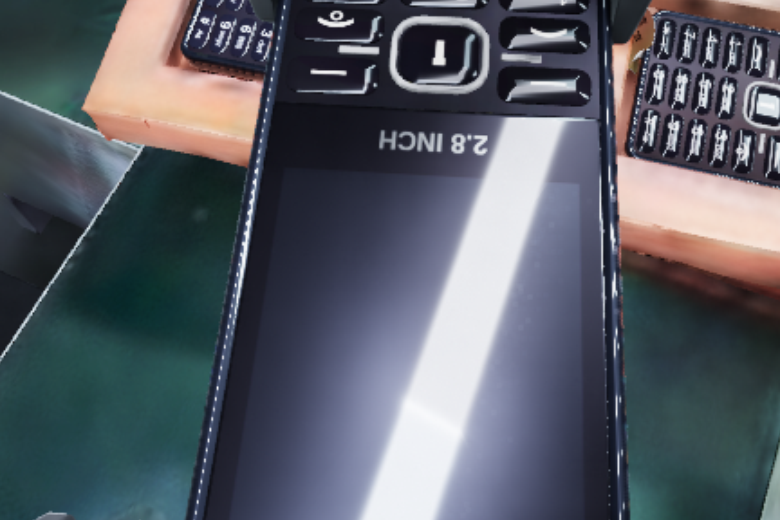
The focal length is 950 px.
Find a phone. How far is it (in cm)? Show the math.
Location: (378, 300)
Opposite edges: (247, 172), (617, 172)
Apparent span = 617 - 247 = 370 px
Real span: about 5.4 cm
Depth = focal length * real span / apparent span = 950 * 5.4 / 370 = 13.9 cm
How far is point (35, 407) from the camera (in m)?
0.374
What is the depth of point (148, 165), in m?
0.427
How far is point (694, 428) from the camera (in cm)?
36.6
